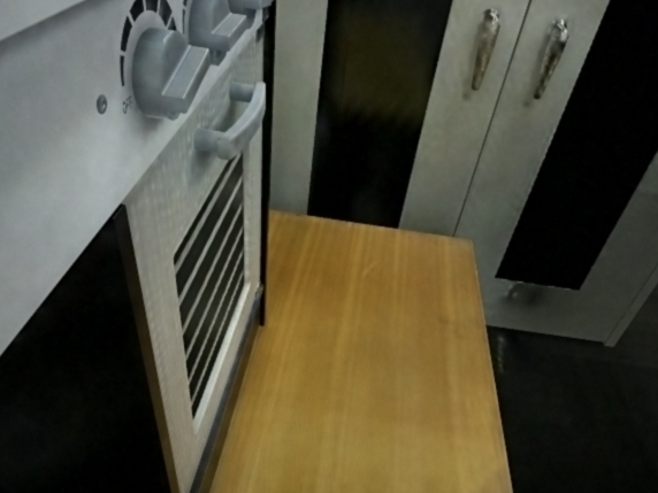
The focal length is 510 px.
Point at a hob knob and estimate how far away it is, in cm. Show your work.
Location: (177, 62)
Opposite edges: (144, 114), (182, 34)
Size in pixels = sqrt((182 - 144)**2 + (114 - 34)**2) = 89 px
Actual size ~ 4.0 cm
Distance = focal length * actual size / size in pixels = 510 * 4.0 / 89 = 22.9 cm
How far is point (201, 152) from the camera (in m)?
0.336
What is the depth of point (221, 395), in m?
0.517
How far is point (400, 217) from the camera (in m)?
1.040
